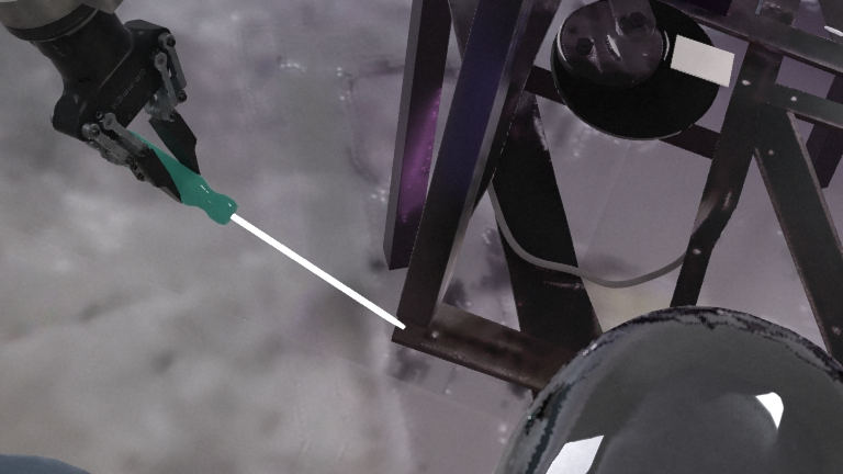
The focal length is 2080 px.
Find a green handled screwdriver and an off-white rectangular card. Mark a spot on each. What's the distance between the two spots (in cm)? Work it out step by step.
Green handled screwdriver: pixel (222, 205), depth ≈ 137.4 cm
Off-white rectangular card: pixel (704, 61), depth ≈ 150.9 cm
Offset across the image ≈ 35.2 cm
Depth offset = 150.9 - 137.4 = 13.5 cm
Total distance = √(offset across the image² + depth offset²) = √(35.2² + 13.5²) = 37.7 cm
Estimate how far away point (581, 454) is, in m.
0.616
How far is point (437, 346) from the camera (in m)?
1.424
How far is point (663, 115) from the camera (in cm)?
148.5
